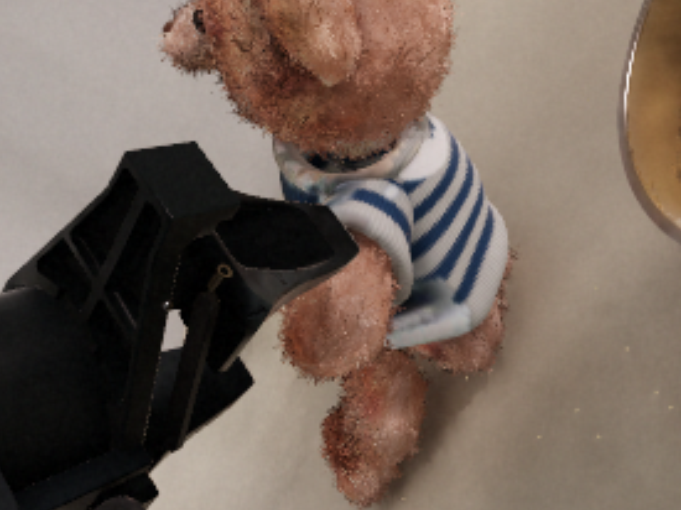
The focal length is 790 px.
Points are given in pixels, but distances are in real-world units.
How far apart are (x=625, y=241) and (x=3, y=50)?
0.642 metres

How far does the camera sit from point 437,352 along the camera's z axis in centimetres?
34.4

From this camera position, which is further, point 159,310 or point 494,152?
point 494,152

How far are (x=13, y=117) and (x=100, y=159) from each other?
3.76 inches

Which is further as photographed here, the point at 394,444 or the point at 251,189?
the point at 251,189

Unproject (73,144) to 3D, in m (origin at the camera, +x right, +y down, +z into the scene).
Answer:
(-0.278, -0.115, 0.809)

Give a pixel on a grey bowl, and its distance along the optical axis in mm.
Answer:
[650, 95], 223 mm

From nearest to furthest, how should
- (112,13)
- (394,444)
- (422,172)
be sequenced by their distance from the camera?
(422,172) → (394,444) → (112,13)

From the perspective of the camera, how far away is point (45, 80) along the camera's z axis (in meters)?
0.763

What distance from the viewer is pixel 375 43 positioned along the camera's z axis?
0.266m

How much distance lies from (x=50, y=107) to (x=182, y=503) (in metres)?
0.416

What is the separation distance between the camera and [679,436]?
0.823 feet

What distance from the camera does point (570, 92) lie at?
0.382m

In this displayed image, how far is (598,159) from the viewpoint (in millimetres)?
343

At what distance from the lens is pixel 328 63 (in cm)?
24.5

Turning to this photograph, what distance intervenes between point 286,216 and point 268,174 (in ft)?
1.948

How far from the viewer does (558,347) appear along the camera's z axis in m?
0.320

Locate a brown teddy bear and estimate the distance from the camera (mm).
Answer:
(342, 53), 249 mm

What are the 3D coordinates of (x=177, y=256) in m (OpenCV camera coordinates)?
(-0.035, 0.000, 0.170)
